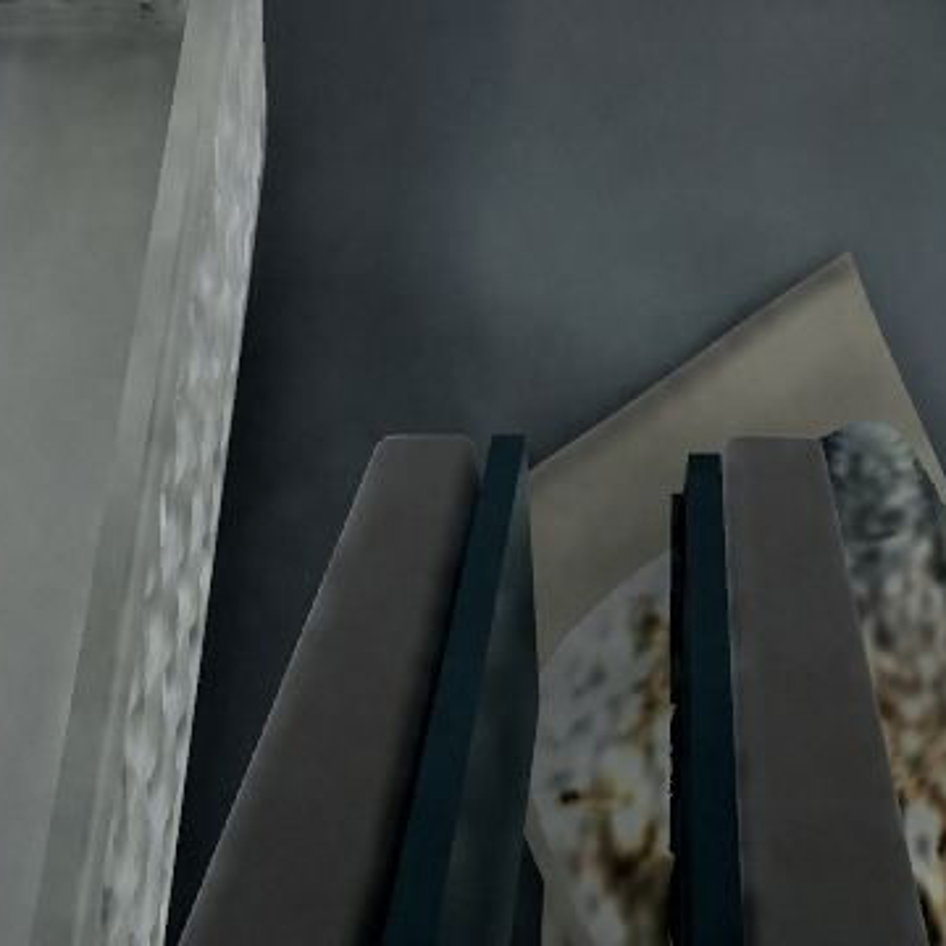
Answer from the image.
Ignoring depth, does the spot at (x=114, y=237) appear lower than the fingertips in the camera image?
No.
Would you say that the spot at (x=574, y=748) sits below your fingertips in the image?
Yes.
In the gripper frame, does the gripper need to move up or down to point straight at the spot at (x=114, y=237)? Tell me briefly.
Move the gripper down.
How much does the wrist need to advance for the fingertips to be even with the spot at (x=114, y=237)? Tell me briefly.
Approximately 14.8 centimeters.
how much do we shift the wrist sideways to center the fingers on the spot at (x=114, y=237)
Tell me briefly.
About 8.2 centimeters to the left.
